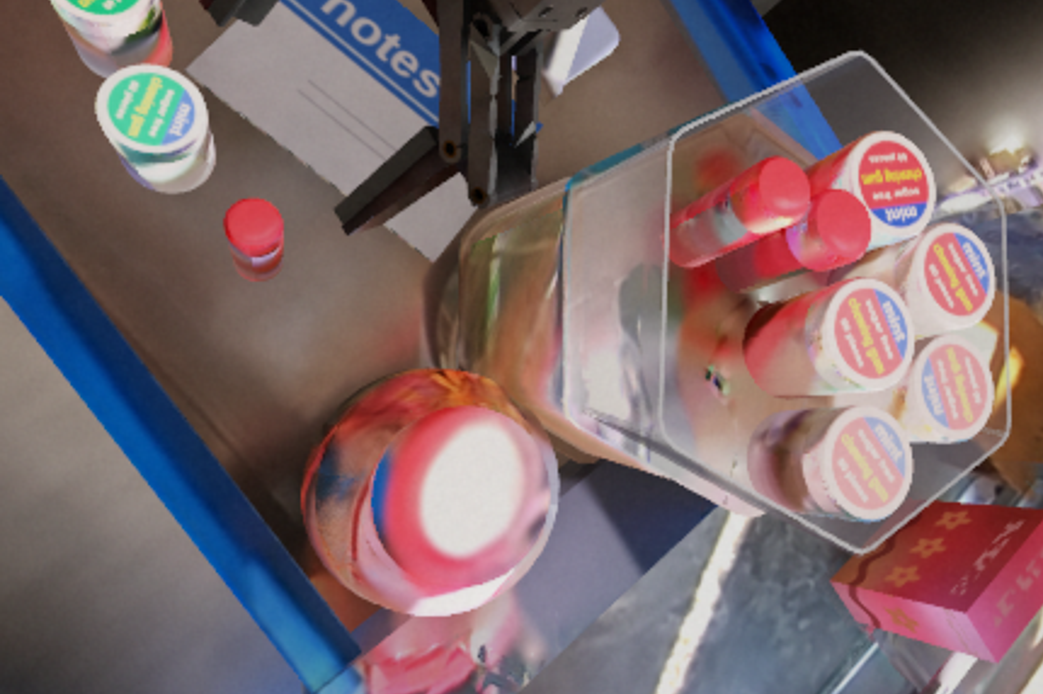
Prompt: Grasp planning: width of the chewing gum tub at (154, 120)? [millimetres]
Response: ~55 mm.

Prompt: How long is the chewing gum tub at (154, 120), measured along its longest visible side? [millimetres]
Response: ~80 mm.

